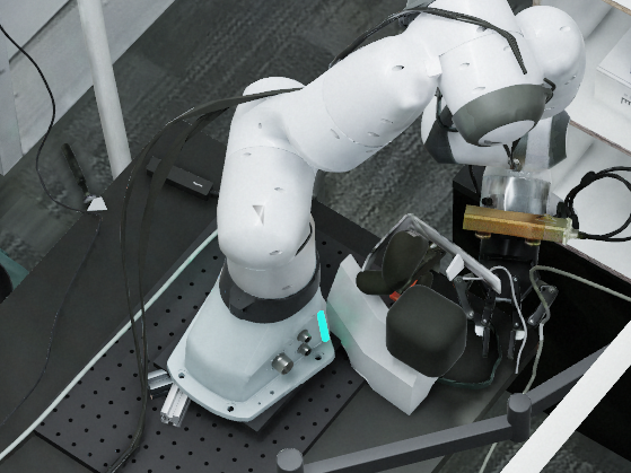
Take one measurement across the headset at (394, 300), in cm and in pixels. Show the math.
True size ≈ 19.3 cm
Endpoints: (344, 260), (461, 354)
Size in the image = √((461 - 344)² + (354 - 260)²) = 150 px
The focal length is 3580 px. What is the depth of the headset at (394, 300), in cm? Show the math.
Distance from the camera = focal length × true size / size in the image = 3580 × 19.3 / 150 = 460.6 cm
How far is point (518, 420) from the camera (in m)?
4.168
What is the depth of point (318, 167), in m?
4.181
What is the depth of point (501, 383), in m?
4.571
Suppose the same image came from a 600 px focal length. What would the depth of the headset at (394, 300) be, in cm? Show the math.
Distance from the camera = focal length × true size / size in the image = 600 × 19.3 / 150 = 77.2 cm
